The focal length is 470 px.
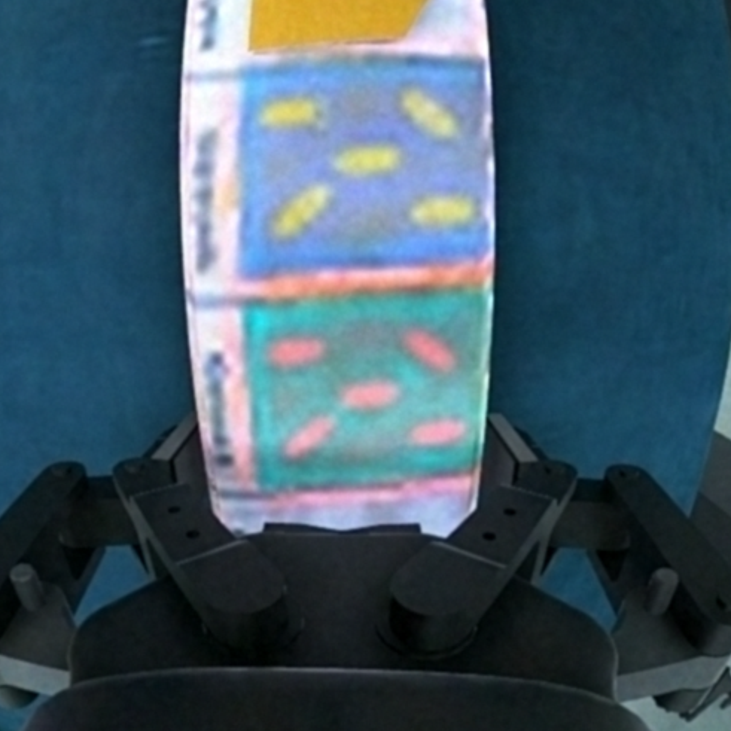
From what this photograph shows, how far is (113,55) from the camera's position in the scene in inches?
4.59

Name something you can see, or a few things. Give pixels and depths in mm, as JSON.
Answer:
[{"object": "long patterned package", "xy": [316, 261], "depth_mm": 108}]

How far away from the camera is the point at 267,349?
0.11 metres

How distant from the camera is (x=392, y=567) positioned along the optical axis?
2.97 inches

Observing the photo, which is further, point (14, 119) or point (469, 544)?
point (14, 119)

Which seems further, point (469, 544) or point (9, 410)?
point (9, 410)

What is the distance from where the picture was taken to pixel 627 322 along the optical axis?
15.2cm

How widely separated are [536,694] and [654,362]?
0.17 meters

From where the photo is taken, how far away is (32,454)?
15.6cm

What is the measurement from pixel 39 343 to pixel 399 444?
0.438 feet

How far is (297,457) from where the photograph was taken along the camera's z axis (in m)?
0.12

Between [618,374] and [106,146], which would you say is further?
[618,374]

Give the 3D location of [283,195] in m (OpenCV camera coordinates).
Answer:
(-0.019, -0.040, 0.103)

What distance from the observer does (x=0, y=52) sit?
0.11 meters

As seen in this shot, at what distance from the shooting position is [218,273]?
10.8 centimetres

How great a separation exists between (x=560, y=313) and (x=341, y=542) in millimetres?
110

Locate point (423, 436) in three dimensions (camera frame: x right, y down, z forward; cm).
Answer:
(1.5, 1.9, 12.2)

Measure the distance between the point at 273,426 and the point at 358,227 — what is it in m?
0.06
